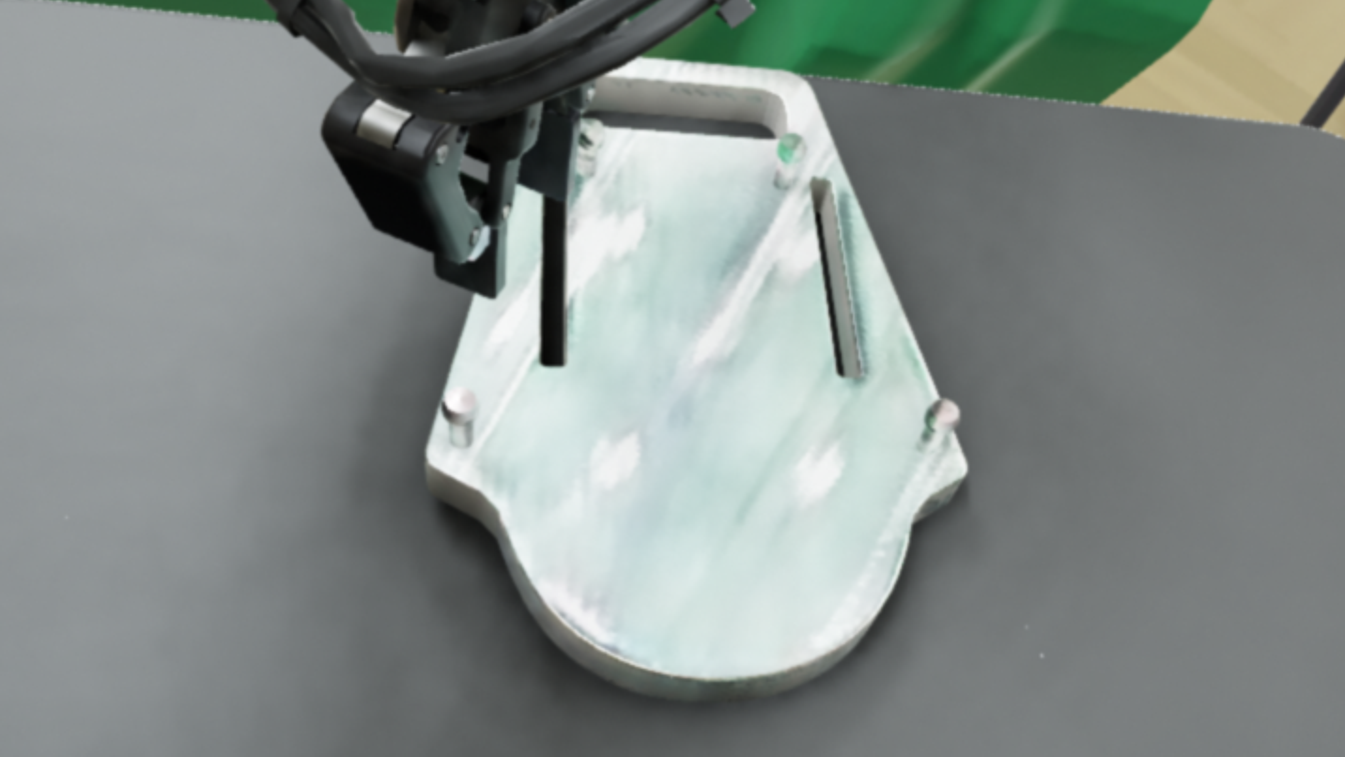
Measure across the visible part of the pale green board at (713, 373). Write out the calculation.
True span ≈ 18.9 cm
Endpoints: (437, 499), (895, 291)
Span in the image = √((895 − 437)² + (499 − 291)²) = 503 px
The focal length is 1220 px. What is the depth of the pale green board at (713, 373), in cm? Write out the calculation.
Depth = focal length × true span / span in the image = 1220 × 18.9 / 503 = 45.8 cm
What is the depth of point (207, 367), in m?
0.426
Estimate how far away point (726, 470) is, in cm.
42.0
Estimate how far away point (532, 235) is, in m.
0.461
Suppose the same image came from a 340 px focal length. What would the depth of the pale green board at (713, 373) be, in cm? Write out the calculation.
Depth = focal length × true span / span in the image = 340 × 18.9 / 503 = 12.8 cm
